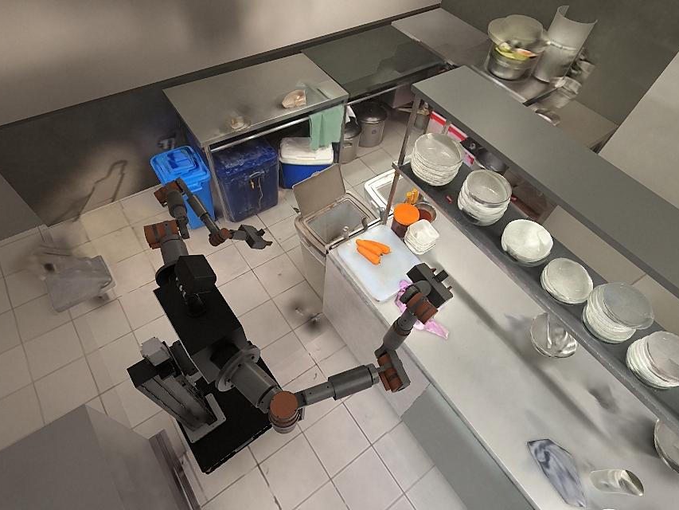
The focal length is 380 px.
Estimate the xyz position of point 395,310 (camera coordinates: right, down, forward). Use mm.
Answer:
(282, 280, 1917)

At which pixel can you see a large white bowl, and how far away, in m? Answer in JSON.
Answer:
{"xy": [439, 147], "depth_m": 1.752}

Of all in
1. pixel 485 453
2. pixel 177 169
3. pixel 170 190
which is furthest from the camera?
pixel 177 169

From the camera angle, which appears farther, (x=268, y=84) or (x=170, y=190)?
(x=268, y=84)

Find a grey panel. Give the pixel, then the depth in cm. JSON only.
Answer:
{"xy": [479, 482], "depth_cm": 180.0}

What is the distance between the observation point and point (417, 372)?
182.4 cm

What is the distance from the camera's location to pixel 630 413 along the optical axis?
1697 mm

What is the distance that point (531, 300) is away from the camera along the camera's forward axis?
200.2cm

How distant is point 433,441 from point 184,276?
164.6cm

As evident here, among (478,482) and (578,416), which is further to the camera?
(478,482)

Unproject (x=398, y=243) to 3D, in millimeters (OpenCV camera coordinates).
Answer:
(332, -64, 2131)

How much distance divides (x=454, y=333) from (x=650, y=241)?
3.076ft

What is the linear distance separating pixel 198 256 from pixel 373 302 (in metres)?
1.01

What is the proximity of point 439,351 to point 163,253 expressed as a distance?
128.7 cm

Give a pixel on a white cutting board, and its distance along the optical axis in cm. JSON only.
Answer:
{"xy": [381, 282], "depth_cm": 197.7}

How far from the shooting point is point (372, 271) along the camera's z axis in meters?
2.01

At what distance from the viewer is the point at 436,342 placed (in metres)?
1.83

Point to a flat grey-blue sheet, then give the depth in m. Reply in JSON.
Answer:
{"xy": [570, 491], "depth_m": 1.495}

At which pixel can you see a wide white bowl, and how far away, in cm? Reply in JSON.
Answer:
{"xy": [523, 244], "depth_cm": 155.2}

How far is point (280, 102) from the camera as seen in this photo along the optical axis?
9.288 ft

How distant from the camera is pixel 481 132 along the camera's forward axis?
135.5 cm

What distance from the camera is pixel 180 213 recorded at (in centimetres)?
161.2

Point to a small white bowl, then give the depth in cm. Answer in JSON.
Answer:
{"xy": [425, 230], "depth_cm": 209.8}
